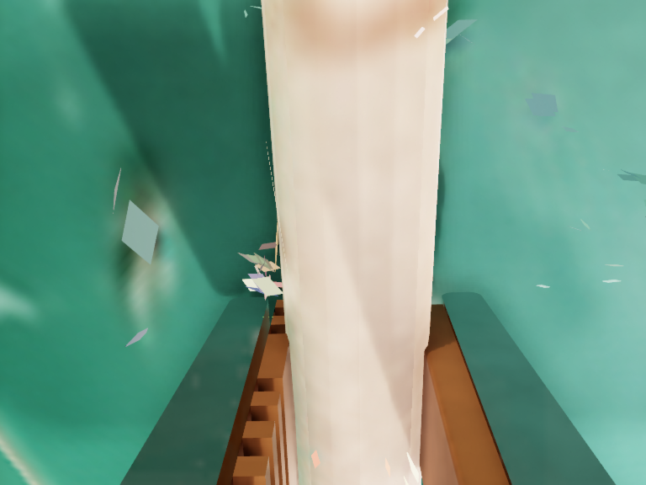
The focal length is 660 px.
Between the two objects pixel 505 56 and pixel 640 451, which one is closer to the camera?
pixel 505 56

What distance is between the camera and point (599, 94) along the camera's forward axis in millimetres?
66

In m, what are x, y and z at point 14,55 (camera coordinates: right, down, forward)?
(-0.031, -0.019, 0.065)

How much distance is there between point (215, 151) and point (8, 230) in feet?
0.085

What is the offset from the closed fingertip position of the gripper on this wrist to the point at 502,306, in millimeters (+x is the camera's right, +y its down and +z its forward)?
(18, -5, 8)

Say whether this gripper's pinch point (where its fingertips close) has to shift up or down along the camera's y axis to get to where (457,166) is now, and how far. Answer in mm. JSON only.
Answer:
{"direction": "up", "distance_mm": 21}

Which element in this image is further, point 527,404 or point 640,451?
point 640,451

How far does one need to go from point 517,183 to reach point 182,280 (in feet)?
0.129

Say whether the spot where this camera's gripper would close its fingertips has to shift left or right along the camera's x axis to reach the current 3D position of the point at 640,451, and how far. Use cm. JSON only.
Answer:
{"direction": "right", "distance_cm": 3.9}

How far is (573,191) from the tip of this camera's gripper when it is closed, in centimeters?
3.0

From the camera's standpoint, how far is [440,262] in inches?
2.95

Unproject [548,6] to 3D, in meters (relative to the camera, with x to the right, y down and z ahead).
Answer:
(0.021, -0.022, 0.062)

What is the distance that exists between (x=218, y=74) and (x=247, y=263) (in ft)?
0.071

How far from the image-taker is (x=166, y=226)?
0.242 ft

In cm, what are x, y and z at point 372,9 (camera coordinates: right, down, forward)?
(0.3, -1.4, 4.1)

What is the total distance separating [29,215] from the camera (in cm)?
7.3

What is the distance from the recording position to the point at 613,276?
0.075 metres

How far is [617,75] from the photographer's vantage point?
0.065 metres

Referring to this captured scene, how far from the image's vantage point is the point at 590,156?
0.226 feet

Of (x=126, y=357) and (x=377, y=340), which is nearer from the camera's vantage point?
(x=377, y=340)

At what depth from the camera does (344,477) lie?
2.38 inches

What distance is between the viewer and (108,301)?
0.078 m

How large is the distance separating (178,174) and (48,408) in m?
0.039
